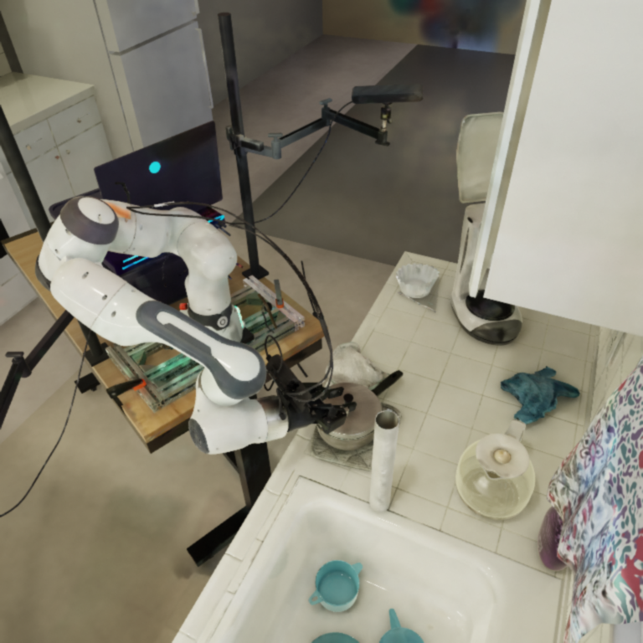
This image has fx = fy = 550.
The distance from the camera to the white paper filter seen at x=413, y=280 exceeds that to the tube seen at x=383, y=473 by 0.67 m.
Of the two, the spot at x=565, y=196 and the spot at x=222, y=244, the one nearest the camera is the spot at x=565, y=196.
In camera coordinates, the teal container seen at x=344, y=580 has a depth of 1.23 m.
Going straight from the white paper filter seen at x=413, y=280 to the teal container seen at x=344, y=580 covers 0.90 m.
The range from the camera to the glass coffee carafe seen at x=506, y=480 is 1.05 m.
As far as I can tell, the blue cloth seen at x=537, y=398 is 1.33 m from the camera.
